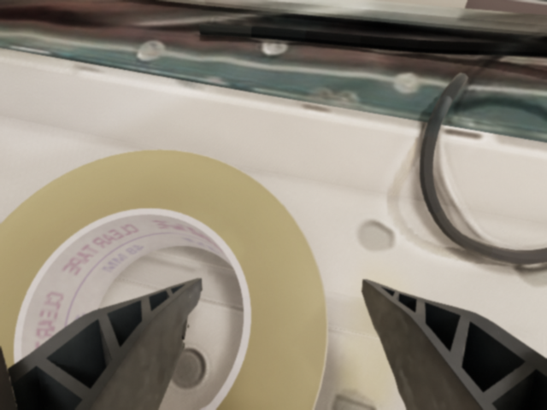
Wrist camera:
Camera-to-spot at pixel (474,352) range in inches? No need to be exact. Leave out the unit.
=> 3
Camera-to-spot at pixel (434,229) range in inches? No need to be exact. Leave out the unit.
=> 7
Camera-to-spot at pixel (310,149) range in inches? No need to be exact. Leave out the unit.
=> 7
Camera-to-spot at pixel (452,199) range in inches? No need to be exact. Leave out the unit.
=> 7
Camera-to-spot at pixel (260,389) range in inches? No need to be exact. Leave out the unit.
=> 4
